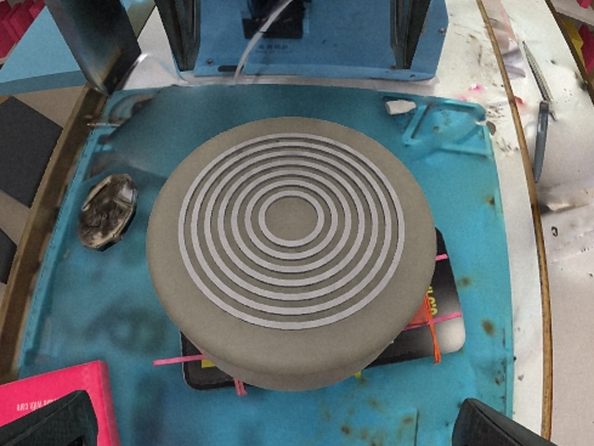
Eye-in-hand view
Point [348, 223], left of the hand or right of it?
right
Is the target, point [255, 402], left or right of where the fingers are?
left
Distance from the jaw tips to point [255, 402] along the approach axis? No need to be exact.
4 inches
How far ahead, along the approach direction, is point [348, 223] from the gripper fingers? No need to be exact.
3 inches
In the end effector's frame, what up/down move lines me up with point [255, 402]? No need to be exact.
down: 3 inches
